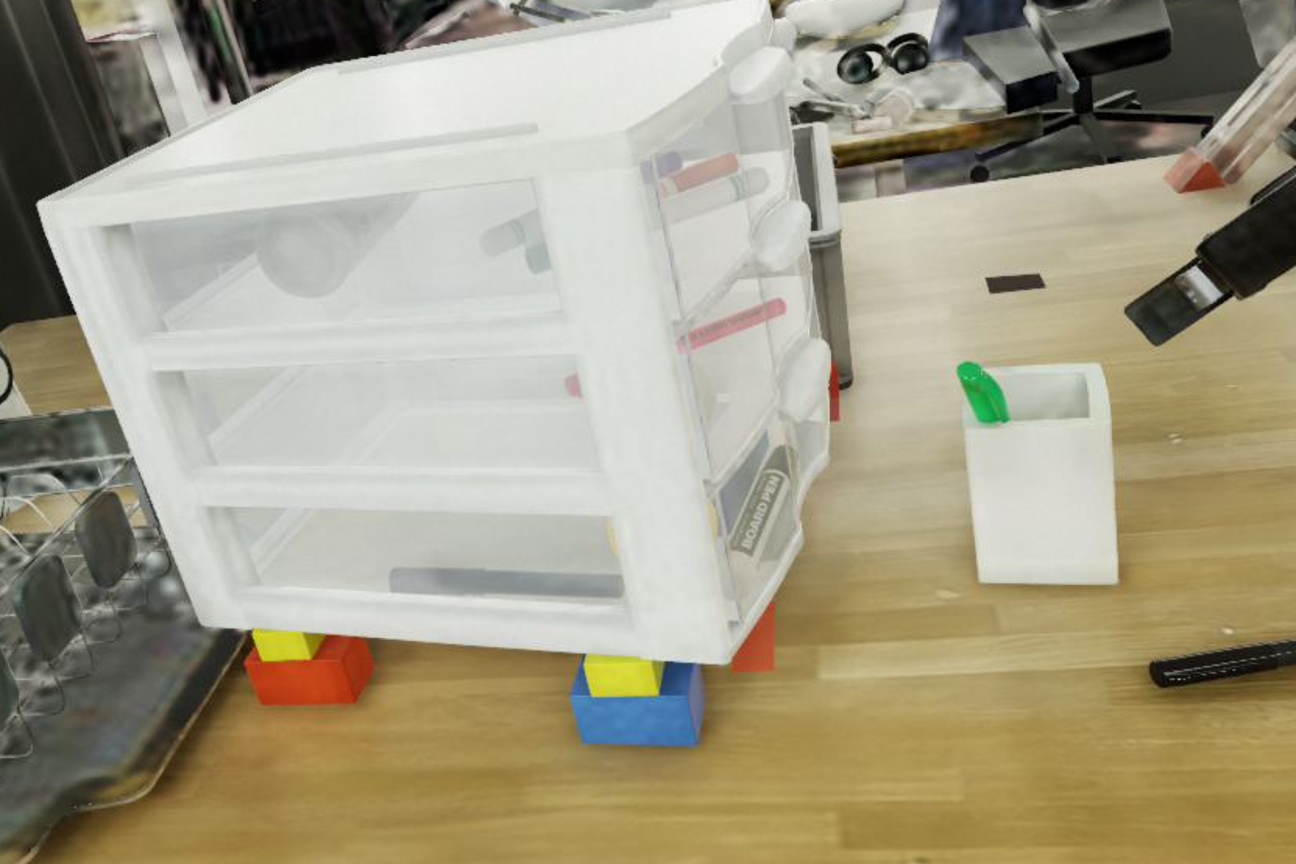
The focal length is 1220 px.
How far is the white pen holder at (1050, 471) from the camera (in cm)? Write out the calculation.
Physical size ~ 11.5 cm
Edges: (1034, 364), (1044, 583)
Size in the image = sqrt((1044 - 1034)**2 + (583 - 364)**2) = 219 px
Distance from the camera = focal length * physical size / size in the image = 1220 * 11.5 / 219 = 64.1 cm
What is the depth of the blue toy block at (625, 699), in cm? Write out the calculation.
Physical size ~ 6.8 cm
Edges: (569, 698), (704, 702)
Size in the image = sqrt((704 - 569)**2 + (702 - 698)**2) = 135 px
Distance from the camera = focal length * physical size / size in the image = 1220 * 6.8 / 135 = 61.5 cm
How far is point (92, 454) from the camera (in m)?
0.858
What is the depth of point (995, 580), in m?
0.646
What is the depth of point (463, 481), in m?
0.569
